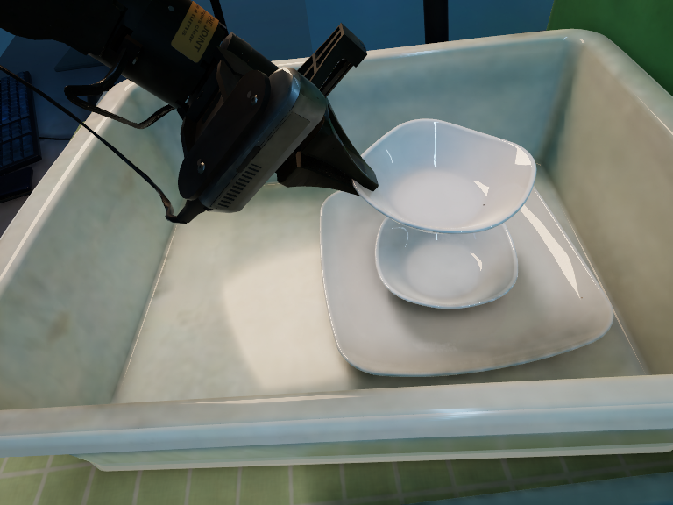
> Which of point (131, 96) and the white dish at (498, 174) is at the greater distance from the camera?
point (131, 96)
> depth check: point (538, 307) beyond point (1, 270)?
yes
> Camera distance of point (640, 53) (millimeters)?
around 399 mm
> Does point (214, 423) sit beyond the 110 mm mark from the camera?
yes
